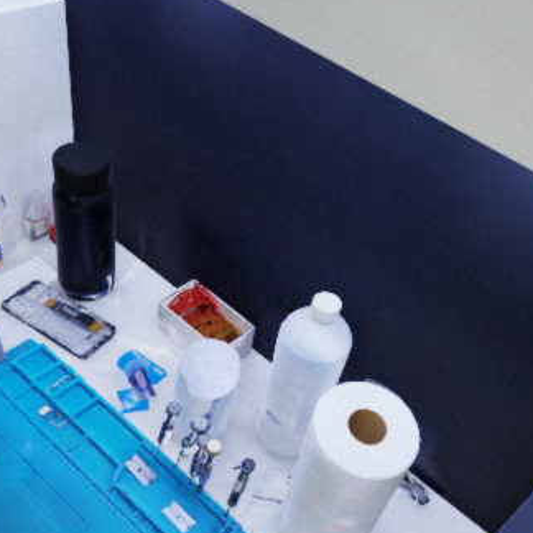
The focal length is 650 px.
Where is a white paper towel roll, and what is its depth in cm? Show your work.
Position in the image: (329, 525)
Opposite edges: (299, 454), (389, 499)
Span in pixels = √((389 − 299)² + (499 − 454)²) = 101 px
Actual span ≈ 10.2 cm
Distance from the camera = focal length × actual span / span in pixels = 650 × 10.2 / 101 = 65.6 cm
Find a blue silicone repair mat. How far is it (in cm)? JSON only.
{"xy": [78, 522], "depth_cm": 75.8}
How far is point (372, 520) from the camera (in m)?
0.691
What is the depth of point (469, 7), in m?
0.270
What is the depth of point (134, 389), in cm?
89.8
